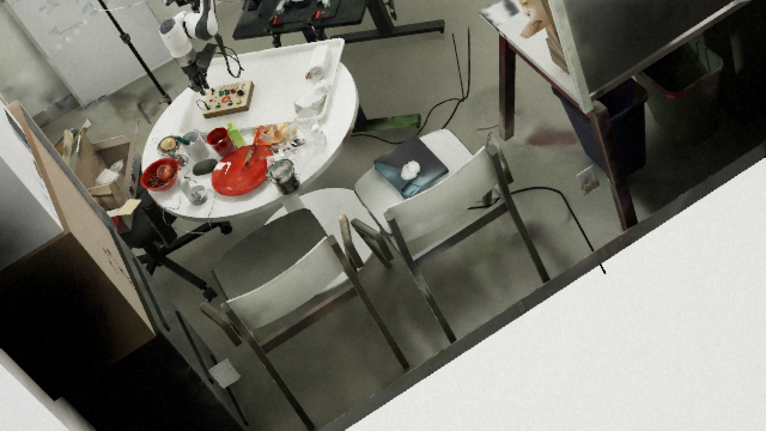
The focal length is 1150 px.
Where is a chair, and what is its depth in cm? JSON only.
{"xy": [461, 184], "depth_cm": 398.8}
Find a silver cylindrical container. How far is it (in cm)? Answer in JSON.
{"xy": [283, 172], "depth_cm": 419.6}
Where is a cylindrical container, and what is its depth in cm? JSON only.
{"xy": [290, 184], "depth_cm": 414.8}
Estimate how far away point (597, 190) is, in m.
4.673
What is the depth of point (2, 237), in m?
3.206
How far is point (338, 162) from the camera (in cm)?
531.2
